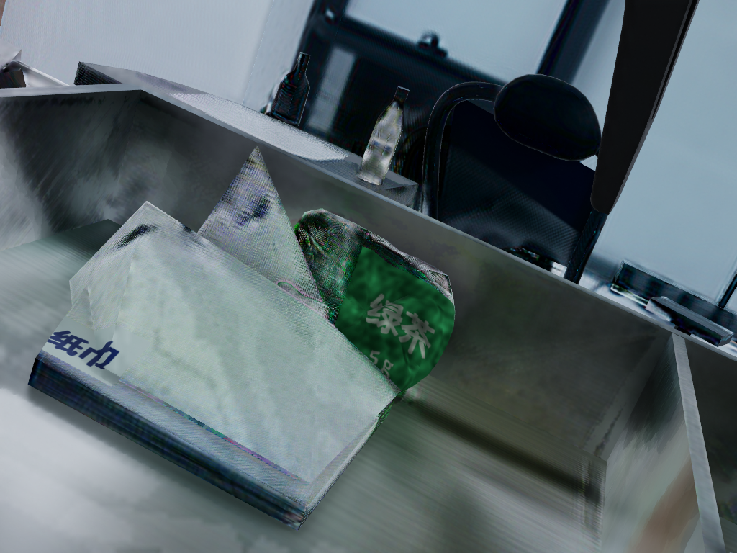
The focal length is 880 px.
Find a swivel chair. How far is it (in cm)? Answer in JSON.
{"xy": [527, 167], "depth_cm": 206.3}
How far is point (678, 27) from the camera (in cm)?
12.0
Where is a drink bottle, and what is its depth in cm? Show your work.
Position in the image: (387, 132)
Edges: (368, 182), (403, 87)
Size in the image = √((403 - 368)² + (182 - 87)²) = 101 px
Actual size ≈ 21.7 cm
Distance = focal length · actual size / size in the image = 880 · 21.7 / 101 = 189.1 cm
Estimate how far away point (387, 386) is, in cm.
38.3
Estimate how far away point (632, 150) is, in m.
0.133
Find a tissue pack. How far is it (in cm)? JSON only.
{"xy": [139, 351], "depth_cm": 34.7}
